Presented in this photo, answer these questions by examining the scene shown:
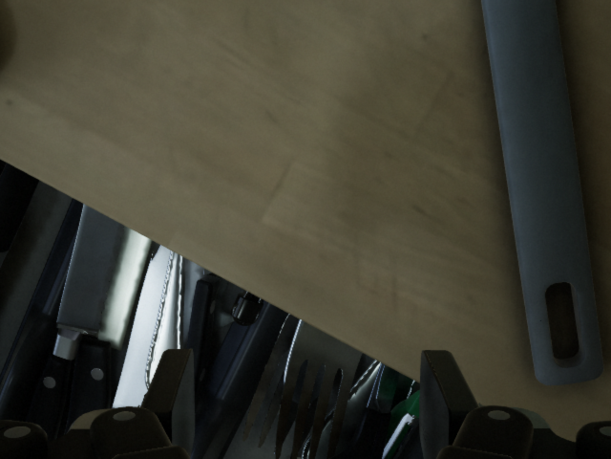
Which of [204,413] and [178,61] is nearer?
[178,61]

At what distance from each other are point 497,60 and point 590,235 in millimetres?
63

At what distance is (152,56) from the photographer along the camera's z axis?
272 millimetres

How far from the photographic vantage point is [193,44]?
270 mm

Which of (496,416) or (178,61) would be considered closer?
(496,416)

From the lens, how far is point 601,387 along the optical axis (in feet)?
0.932

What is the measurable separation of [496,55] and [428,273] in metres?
0.071

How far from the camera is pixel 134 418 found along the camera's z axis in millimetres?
154

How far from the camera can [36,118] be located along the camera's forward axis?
10.99 inches

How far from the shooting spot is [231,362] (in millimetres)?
480

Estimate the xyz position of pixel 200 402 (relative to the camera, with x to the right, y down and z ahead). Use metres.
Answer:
(-0.058, 0.096, 0.490)

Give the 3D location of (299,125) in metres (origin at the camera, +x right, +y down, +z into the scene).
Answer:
(-0.002, -0.032, 0.273)

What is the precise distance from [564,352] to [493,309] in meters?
0.027

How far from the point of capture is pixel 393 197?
27.6 cm

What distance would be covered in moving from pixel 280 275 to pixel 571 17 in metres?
0.118

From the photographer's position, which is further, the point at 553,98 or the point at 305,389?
the point at 305,389

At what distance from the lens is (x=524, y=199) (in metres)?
0.263
